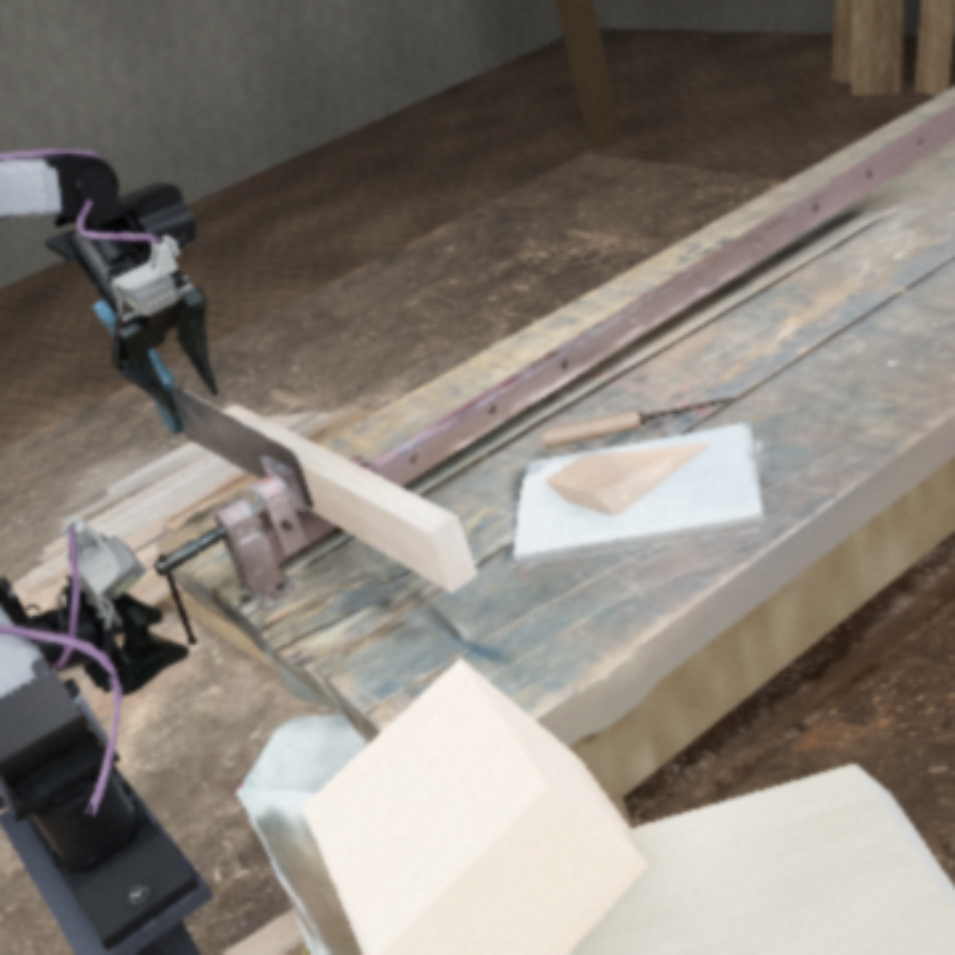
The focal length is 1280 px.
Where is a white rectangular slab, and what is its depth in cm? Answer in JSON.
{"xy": [685, 502], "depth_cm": 120.7}
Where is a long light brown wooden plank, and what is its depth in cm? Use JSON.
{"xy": [391, 515], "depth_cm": 109.0}
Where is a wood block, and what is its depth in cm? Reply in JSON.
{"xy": [468, 847], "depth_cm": 42.9}
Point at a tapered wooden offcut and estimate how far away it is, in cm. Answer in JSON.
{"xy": [603, 489], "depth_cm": 120.4}
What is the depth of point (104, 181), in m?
1.304
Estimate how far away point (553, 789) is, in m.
0.439
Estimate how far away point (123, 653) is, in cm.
119.5
